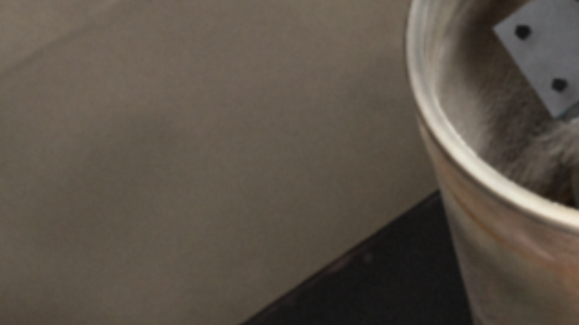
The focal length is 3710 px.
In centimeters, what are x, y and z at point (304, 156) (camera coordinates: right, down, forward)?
(0.8, -0.4, 214.7)

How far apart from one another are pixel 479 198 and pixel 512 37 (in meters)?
0.04

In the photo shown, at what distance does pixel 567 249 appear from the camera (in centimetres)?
88.6

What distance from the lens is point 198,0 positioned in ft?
7.36

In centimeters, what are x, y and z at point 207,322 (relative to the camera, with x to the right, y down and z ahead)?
(-4.6, 9.0, 207.7)

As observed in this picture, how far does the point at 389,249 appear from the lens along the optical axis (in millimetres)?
1059

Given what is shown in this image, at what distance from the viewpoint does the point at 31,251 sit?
2.13m

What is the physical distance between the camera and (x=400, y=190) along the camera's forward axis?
211.7 cm

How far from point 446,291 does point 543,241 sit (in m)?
0.16

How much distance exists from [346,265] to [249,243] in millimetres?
1053

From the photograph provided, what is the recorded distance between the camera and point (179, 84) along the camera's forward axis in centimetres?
220.0

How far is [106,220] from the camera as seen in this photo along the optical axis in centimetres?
214.0

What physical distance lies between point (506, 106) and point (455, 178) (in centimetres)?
9.9

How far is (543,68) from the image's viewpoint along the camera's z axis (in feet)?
2.87

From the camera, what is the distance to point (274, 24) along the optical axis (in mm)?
2220

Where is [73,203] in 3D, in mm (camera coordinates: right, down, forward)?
(-125, 24, 2152)

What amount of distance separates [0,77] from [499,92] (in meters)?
1.26
